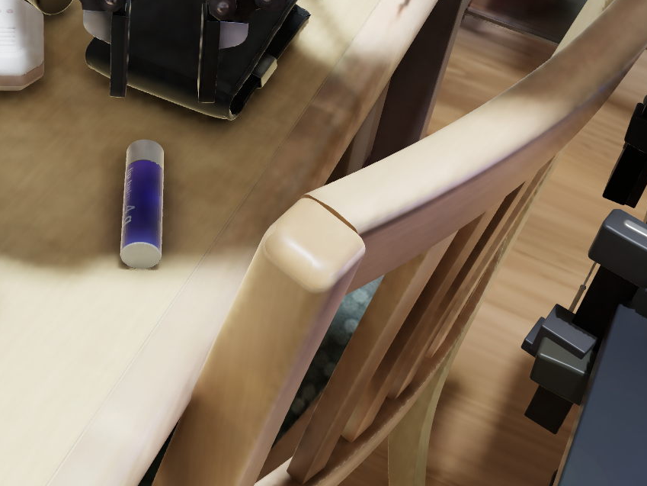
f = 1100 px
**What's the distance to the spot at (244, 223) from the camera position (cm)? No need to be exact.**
52 centimetres

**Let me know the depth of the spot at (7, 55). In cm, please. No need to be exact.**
54 centimetres

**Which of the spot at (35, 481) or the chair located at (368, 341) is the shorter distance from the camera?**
the spot at (35, 481)

